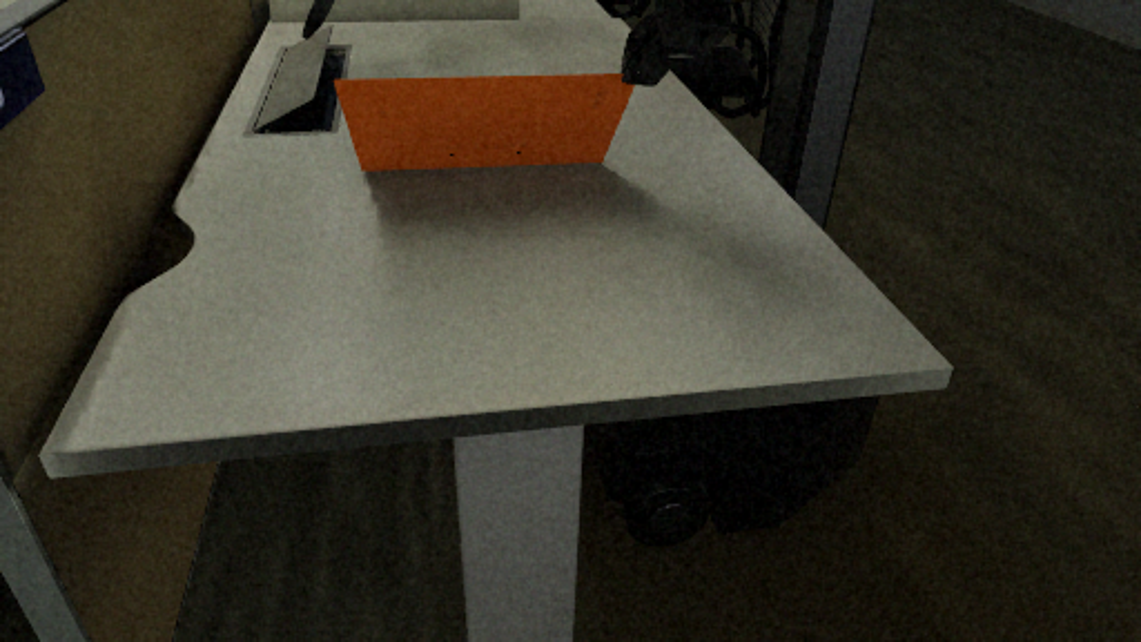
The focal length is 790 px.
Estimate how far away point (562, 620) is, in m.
1.104
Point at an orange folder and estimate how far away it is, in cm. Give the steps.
Pixel: (384, 108)
Edges: (347, 125), (621, 119)
Size in the image = sqrt((621 - 347)^2 + (125 - 119)^2) = 274 px
Real size ≈ 34.0 cm
Distance from the camera = focal length * real size / size in the image = 790 * 34.0 / 274 = 98.0 cm
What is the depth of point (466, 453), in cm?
89.8
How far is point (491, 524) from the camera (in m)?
0.970
